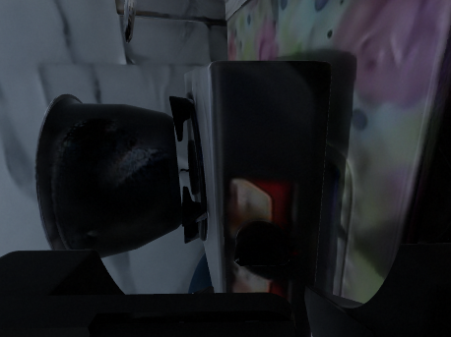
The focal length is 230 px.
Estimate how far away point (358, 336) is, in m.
0.07
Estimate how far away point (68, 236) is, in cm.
23.3
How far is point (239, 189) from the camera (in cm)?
17.6
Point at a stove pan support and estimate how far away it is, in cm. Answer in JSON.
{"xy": [195, 230], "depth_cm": 37.2}
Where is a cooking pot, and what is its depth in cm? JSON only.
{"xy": [98, 200], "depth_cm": 23.5}
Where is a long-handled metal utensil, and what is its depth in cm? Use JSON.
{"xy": [132, 8], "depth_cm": 20.8}
